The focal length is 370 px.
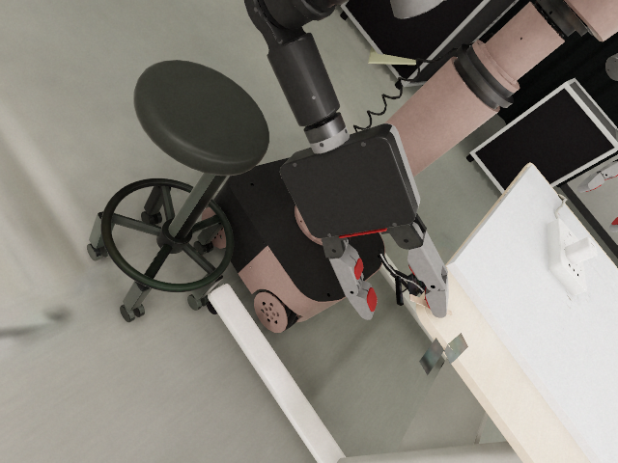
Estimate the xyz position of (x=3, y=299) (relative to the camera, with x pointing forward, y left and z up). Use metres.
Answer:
(0.839, 0.701, -0.156)

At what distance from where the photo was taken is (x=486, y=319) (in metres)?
0.575

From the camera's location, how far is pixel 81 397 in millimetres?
831

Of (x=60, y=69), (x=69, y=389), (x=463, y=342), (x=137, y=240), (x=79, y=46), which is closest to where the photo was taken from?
(x=463, y=342)

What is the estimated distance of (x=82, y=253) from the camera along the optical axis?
98.3 centimetres

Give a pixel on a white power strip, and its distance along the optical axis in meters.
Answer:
[560, 233], 0.862 meters

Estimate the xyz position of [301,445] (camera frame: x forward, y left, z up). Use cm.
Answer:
(106.4, 2.1, -62.2)

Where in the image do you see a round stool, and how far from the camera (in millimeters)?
[217,126], 694 millimeters

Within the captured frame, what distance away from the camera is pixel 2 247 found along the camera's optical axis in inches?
34.92

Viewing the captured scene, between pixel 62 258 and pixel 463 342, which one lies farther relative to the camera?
pixel 62 258

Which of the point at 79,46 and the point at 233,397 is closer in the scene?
the point at 233,397

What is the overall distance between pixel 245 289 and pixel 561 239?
892mm

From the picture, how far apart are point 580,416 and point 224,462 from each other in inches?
31.17

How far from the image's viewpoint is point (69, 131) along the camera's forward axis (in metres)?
1.135

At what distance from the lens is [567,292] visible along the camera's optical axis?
30.91 inches

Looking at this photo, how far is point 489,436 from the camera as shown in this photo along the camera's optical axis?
153.0 cm

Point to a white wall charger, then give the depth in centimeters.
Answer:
(585, 244), 78.3 centimeters

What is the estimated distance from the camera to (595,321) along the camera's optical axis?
79.4cm

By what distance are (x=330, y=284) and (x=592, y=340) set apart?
620 millimetres

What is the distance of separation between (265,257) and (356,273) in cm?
56.4
